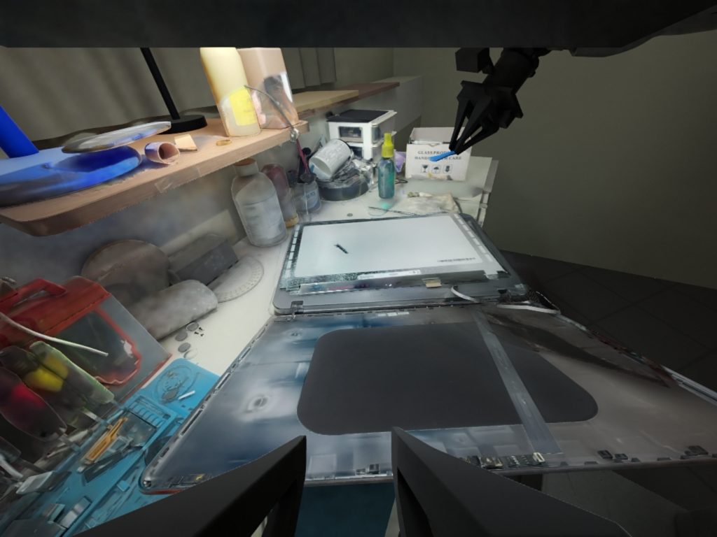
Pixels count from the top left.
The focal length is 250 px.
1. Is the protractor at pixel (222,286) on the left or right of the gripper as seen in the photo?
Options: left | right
left
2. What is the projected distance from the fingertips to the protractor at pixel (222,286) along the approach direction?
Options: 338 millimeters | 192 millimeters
338 millimeters
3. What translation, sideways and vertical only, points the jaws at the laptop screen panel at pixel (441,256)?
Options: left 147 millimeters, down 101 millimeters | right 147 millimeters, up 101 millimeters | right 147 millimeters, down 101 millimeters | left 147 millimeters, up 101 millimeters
right 147 millimeters, up 101 millimeters
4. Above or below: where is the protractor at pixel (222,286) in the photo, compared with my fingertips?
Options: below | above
above
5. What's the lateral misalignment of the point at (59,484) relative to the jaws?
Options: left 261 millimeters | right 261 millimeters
left 261 millimeters
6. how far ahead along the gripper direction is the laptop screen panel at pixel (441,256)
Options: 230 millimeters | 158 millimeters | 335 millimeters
335 millimeters
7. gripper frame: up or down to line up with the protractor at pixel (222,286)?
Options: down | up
up
